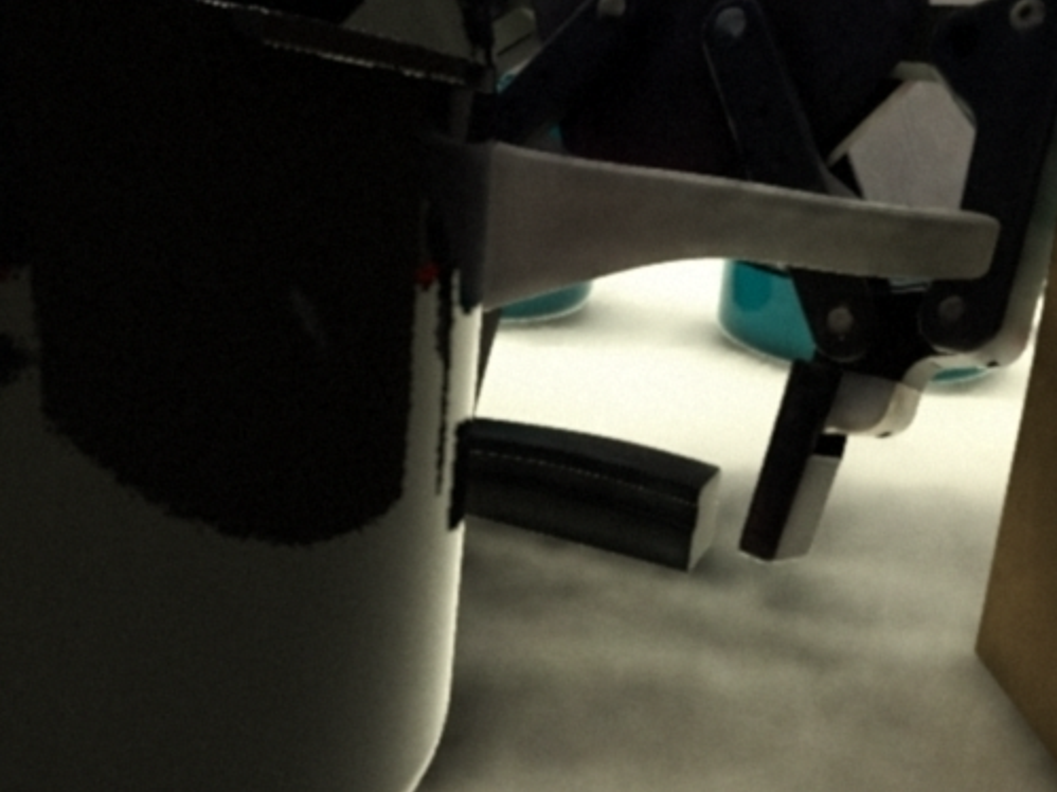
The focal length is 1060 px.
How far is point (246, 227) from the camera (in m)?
0.077
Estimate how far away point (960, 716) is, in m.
0.169
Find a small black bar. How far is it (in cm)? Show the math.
Location: (541, 498)
Opposite edges: (575, 544), (603, 436)
Size in the image = sqrt((603 - 575)**2 + (544 - 436)**2) = 112 px
True size ~ 2.3 cm
Depth = focal length * true size / size in the image = 1060 * 2.3 / 112 = 21.8 cm
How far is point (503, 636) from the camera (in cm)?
17.6
